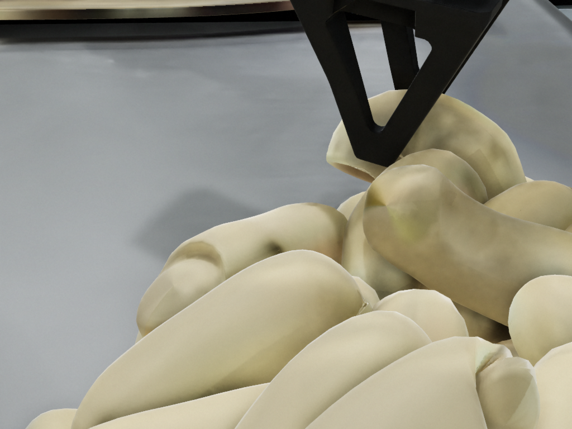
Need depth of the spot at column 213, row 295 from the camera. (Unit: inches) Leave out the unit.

8.3

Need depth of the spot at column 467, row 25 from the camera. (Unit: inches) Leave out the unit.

10.1

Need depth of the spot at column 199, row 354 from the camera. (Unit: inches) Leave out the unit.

7.8

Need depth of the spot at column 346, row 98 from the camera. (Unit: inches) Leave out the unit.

12.0

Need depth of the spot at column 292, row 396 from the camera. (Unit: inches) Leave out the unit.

6.3

